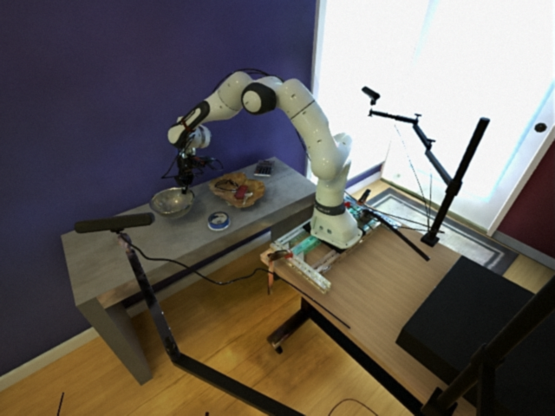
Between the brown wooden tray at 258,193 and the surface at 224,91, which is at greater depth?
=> The brown wooden tray at 258,193.
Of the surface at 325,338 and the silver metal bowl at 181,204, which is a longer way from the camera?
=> The surface at 325,338.
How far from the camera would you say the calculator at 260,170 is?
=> 169.9 cm.
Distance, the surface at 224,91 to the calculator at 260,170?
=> 70.1 cm.
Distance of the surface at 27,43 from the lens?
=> 94.3 cm.
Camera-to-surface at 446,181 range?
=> 109.0 cm.
